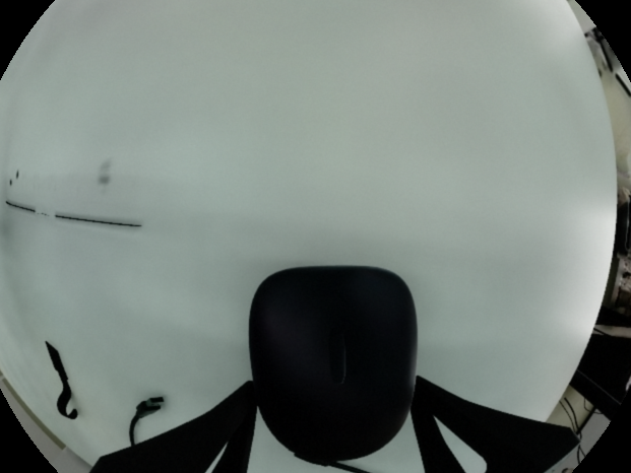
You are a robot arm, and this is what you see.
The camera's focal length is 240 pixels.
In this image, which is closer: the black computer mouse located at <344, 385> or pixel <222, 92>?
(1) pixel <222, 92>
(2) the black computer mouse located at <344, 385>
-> (2)
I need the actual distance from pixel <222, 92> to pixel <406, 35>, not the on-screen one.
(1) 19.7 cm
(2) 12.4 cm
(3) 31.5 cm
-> (2)
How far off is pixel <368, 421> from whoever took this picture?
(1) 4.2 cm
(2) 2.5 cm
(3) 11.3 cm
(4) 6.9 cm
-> (4)
